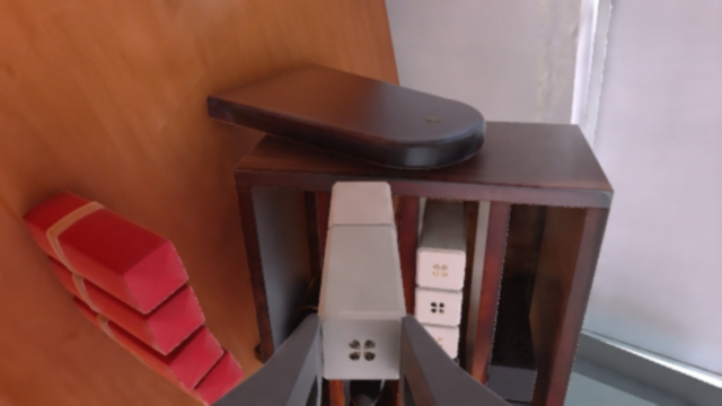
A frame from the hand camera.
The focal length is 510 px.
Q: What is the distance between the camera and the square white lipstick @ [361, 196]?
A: 17.9 centimetres
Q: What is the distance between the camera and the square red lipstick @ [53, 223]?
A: 20.2 centimetres
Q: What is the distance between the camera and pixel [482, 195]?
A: 21.2 centimetres
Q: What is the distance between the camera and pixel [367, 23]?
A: 37.2 centimetres
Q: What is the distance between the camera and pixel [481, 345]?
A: 25.1 centimetres
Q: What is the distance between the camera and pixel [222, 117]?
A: 27.0 centimetres
